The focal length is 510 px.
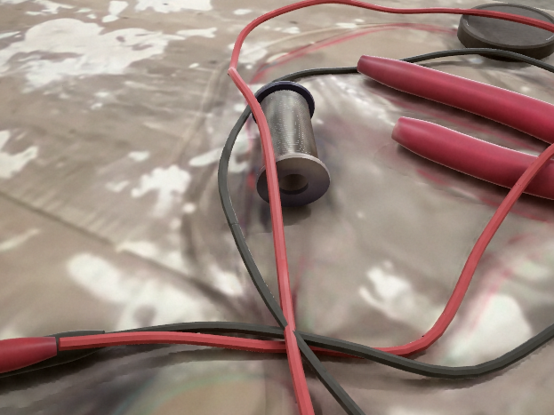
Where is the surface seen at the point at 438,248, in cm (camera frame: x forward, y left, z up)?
(18.9, -6.0, -1.5)

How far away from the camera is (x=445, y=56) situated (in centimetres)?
27.8

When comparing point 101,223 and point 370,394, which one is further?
point 101,223

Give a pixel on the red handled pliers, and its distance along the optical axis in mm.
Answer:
[548, 126], 220 mm

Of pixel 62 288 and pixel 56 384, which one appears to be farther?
pixel 62 288

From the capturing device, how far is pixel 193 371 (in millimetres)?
157

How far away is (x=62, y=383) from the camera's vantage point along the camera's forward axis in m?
0.155

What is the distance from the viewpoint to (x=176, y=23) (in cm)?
32.3

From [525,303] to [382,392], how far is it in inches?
2.36

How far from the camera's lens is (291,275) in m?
0.182

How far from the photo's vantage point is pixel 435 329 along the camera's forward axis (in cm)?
16.1

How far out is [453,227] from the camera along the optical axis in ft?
0.643

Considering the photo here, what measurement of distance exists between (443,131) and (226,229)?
0.322ft

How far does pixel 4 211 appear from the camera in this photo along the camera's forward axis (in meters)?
0.208

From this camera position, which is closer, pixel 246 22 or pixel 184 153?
pixel 184 153

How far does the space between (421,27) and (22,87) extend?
23.1 centimetres

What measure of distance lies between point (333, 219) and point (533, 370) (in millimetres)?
84

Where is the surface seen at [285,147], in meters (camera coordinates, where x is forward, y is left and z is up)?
(0.195, -0.003, 0.023)
